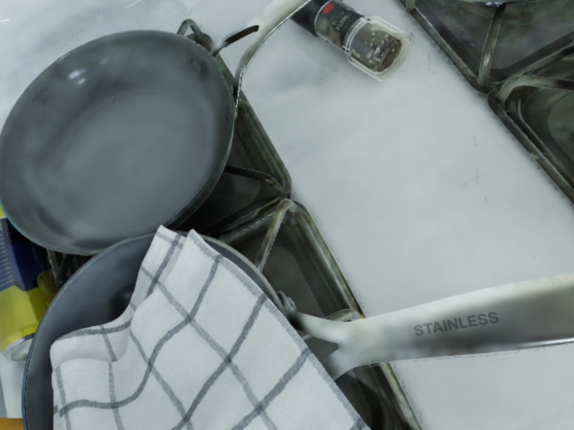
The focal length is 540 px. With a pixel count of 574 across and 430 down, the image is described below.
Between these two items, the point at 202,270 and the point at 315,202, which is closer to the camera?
the point at 202,270

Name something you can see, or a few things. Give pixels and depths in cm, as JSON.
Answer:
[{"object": "pot", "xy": [470, 321], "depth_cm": 25.4}, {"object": "grey frying pan", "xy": [67, 141], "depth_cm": 46.6}, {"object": "grate", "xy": [405, 1], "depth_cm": 50.0}, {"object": "spice grinder jar", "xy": [367, 34], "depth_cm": 45.0}]

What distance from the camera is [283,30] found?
1.730ft

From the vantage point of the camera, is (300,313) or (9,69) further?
(9,69)

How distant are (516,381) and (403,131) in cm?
20.6

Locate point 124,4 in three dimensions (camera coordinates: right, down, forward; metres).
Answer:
(-0.172, -0.224, 0.549)

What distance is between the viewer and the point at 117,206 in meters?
0.430

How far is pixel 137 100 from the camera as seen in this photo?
1.544ft

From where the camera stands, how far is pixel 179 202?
1.380ft

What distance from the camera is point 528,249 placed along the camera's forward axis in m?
0.405

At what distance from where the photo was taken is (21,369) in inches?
16.99

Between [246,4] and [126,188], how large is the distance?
244 mm

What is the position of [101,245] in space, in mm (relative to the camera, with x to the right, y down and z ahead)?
(-145, 24, 407)

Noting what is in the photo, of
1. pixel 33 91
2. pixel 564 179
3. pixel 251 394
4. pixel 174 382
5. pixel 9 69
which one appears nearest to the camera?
pixel 251 394

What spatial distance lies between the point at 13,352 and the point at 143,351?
17.0 cm

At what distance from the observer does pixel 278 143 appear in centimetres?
48.0

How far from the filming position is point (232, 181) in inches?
19.26

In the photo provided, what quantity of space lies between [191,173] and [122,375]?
0.567 ft
